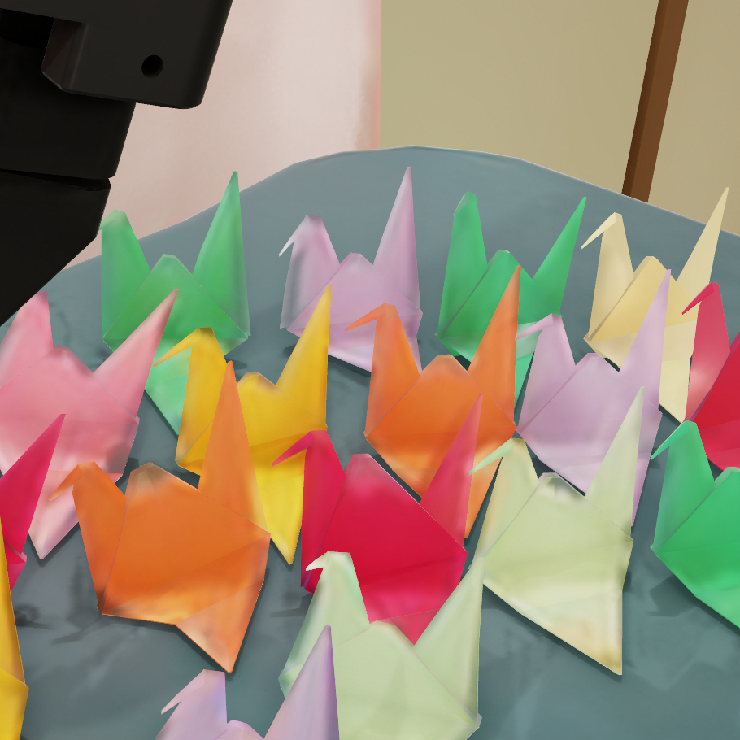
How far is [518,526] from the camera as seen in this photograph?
0.366 m

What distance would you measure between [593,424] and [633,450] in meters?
0.049

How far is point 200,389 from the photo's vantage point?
0.388 m

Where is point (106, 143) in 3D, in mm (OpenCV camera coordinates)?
(-30, -26, 197)

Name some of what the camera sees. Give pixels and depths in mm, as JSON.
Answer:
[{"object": "pale green crane", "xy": [572, 551], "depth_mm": 374}, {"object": "orange crane", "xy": [142, 538], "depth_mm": 347}]

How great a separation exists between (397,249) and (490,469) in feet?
0.235

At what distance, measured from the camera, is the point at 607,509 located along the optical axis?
0.373 metres

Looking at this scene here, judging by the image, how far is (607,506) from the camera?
14.66 inches

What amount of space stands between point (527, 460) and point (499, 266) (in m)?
0.096

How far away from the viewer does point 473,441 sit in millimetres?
361

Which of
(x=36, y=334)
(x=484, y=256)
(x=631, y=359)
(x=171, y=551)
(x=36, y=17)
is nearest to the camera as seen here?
(x=36, y=17)

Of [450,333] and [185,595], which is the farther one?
[450,333]

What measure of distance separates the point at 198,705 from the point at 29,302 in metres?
0.127

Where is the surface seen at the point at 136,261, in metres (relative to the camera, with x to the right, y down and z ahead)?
(-0.058, -0.027, 0.428)

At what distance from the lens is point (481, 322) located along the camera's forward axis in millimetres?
450

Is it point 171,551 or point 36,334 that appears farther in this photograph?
point 36,334

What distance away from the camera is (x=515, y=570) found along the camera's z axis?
370 mm

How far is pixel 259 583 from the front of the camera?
361 mm
